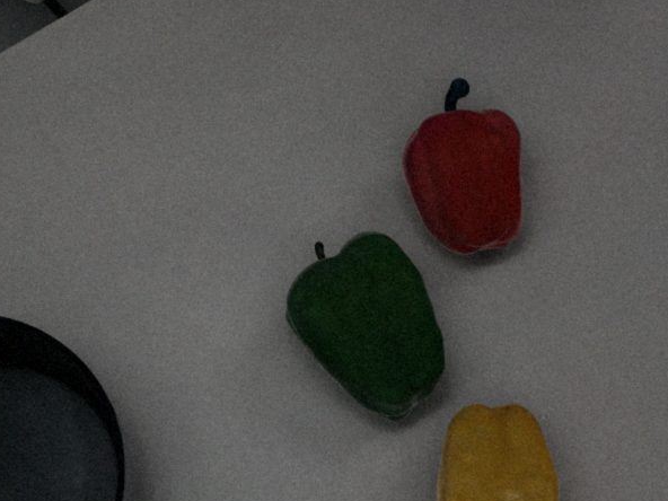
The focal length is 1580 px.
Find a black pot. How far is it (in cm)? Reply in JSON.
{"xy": [1, 427], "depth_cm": 91.5}
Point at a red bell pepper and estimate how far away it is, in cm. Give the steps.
Location: (447, 150)
Opposite edges: (458, 78), (465, 254)
Span in the image = √((465 − 458)² + (254 − 78)²) = 176 px
True span ≈ 9.6 cm
Distance = focal length × true span / span in the image = 1580 × 9.6 / 176 = 86.2 cm
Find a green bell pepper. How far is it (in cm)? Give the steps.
Location: (367, 352)
Opposite edges: (316, 261), (437, 383)
Span in the image = √((437 − 316)² + (383 − 261)²) = 172 px
True span ≈ 9.2 cm
Distance = focal length × true span / span in the image = 1580 × 9.2 / 172 = 84.5 cm
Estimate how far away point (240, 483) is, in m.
0.895
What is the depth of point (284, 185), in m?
0.912
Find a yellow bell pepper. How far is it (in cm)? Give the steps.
Location: (508, 445)
Opposite edges: (436, 498), (559, 498)
Span in the image = 559 − 436 = 123 px
True span ≈ 6.3 cm
Distance = focal length × true span / span in the image = 1580 × 6.3 / 123 = 80.9 cm
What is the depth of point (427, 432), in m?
0.884
